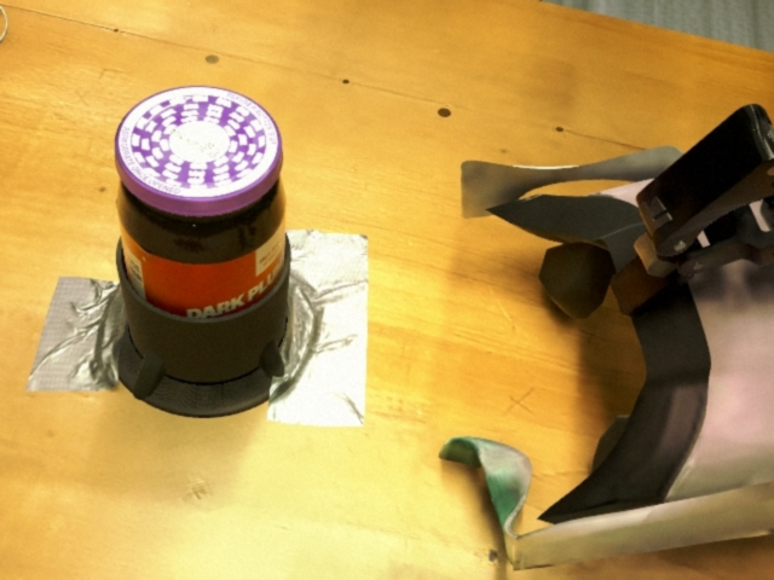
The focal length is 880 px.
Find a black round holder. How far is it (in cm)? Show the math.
Pixel: (212, 377)
Endpoints: (48, 310), (367, 331)
Size in the image = sqrt((367 - 48)^2 + (331 - 310)^2) = 320 px
Physical size ≈ 16.6 cm
Distance from the camera = focal length * physical size / size in the image = 880 * 16.6 / 320 = 45.7 cm
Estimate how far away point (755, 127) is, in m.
0.314
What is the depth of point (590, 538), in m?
0.358
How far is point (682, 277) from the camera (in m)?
0.363
